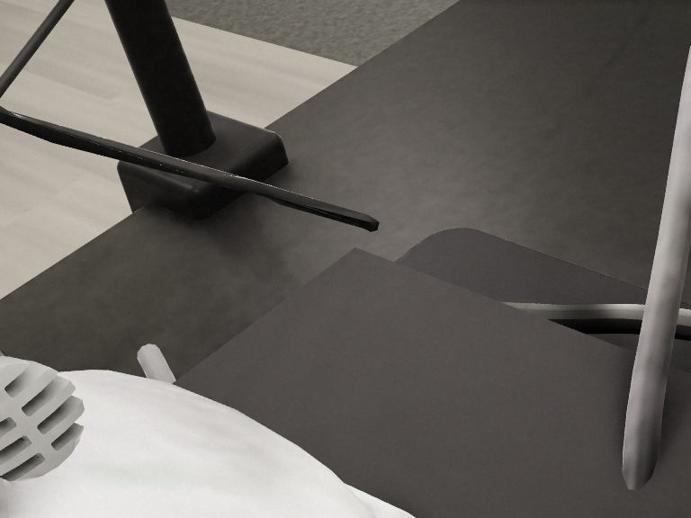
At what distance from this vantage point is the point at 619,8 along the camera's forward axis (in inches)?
28.57

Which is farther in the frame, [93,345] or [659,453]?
[93,345]

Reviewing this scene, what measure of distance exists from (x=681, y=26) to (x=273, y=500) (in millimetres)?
454

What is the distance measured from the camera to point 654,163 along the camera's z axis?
61.7 centimetres

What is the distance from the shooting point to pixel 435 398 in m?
0.42

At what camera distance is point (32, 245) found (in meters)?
2.24

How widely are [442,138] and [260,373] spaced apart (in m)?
0.24

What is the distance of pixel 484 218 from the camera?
61.3 cm

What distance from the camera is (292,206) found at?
49.1cm

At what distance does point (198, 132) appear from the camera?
0.67 m

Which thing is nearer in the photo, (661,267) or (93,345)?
(661,267)

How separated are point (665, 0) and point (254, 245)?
22.2 centimetres

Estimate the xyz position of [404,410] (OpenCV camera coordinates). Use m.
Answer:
(0.015, 0.039, 0.423)

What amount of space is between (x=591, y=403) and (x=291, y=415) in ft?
0.26

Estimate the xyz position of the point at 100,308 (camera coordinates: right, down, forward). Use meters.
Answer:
(-0.092, 0.018, 0.622)

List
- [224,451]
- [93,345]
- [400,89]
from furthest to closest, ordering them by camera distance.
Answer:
[400,89], [93,345], [224,451]

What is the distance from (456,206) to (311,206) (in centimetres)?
14.1

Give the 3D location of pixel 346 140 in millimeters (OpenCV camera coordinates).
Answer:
(1, -49, 685)

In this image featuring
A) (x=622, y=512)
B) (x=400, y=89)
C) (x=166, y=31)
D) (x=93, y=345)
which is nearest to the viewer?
(x=622, y=512)

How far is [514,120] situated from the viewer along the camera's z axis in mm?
666

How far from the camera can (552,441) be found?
400mm

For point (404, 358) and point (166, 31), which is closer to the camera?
point (404, 358)

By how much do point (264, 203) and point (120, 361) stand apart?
0.10 metres
